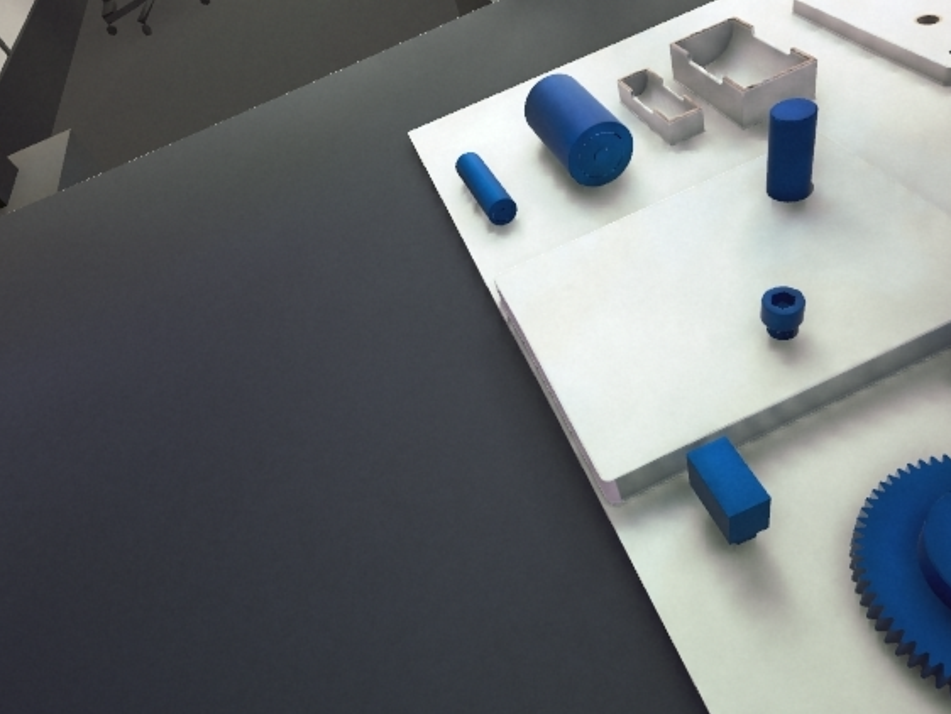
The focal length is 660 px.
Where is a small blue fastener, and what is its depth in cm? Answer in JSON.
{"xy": [782, 324], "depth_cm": 20.5}
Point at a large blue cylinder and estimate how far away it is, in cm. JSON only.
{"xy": [567, 136], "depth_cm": 29.9}
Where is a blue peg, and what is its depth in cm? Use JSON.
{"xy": [797, 161], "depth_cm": 24.2}
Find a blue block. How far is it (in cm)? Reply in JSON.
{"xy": [725, 496], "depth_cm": 17.1}
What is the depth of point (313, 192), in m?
0.393
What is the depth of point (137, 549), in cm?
25.0
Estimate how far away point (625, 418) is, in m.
0.209
